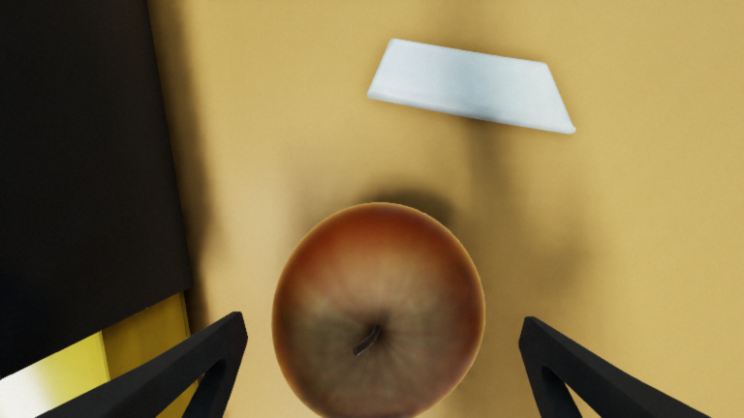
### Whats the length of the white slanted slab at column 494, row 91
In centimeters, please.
9cm

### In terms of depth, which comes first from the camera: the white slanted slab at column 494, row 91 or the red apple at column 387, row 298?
The red apple

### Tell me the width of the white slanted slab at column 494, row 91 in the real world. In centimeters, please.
3cm

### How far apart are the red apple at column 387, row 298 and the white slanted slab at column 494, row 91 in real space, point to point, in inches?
4in

